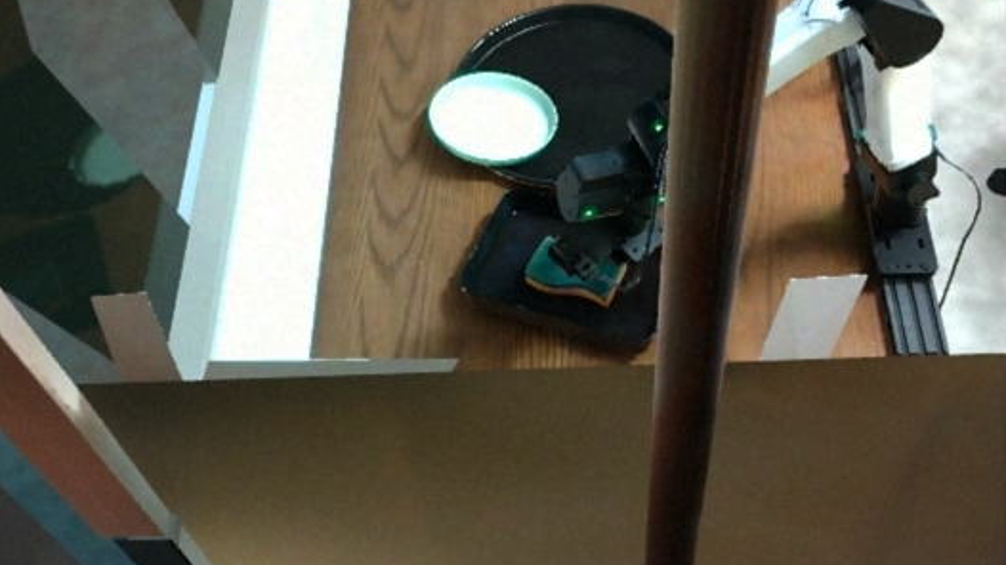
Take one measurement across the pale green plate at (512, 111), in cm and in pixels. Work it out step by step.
Real size ≈ 18.7 cm
Opposite edges: (429, 118), (557, 118)
Apparent size = 557 − 429 = 128 px
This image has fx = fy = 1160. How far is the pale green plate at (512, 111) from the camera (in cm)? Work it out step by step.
Depth = focal length × real size / apparent size = 1160 × 18.7 / 128 = 169.5 cm
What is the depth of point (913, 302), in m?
1.446
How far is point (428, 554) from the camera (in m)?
1.089
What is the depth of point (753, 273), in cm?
152.0
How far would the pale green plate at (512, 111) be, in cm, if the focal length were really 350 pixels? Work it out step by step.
Depth = focal length × real size / apparent size = 350 × 18.7 / 128 = 51.1 cm
